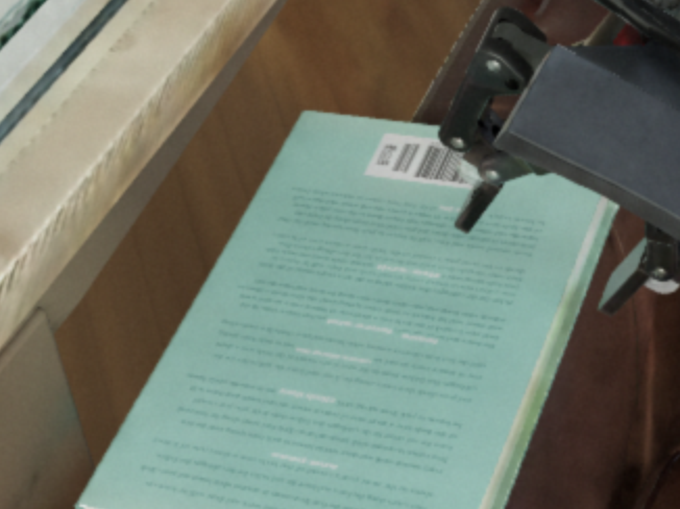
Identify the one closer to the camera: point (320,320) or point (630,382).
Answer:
point (320,320)
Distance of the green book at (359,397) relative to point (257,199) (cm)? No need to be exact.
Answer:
13 cm
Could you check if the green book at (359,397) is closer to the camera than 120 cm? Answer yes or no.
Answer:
yes
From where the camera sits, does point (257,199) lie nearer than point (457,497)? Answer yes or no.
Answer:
no
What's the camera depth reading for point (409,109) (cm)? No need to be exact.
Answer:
184 cm
